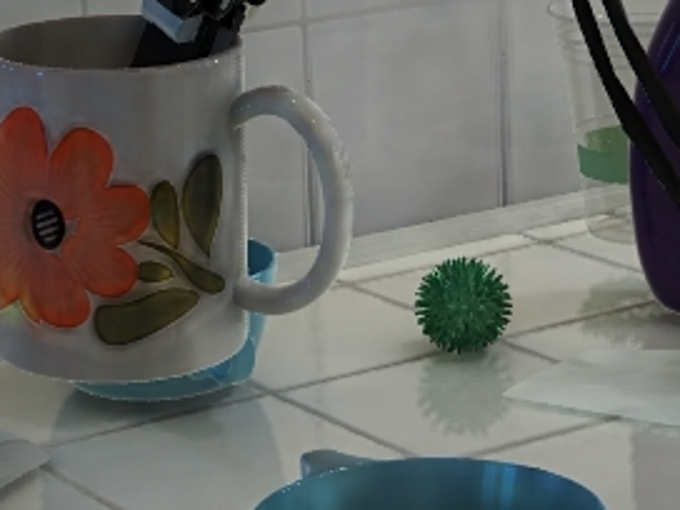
At what distance from the camera does the point at x=508, y=18 appear, in meters?
Answer:
1.323
From the camera, how far is the green spiky ball @ x=468, y=296, in meters?
Answer:
1.144
How far does the camera sit from the white mug @ x=71, y=113, in meters?
Answer:
0.840
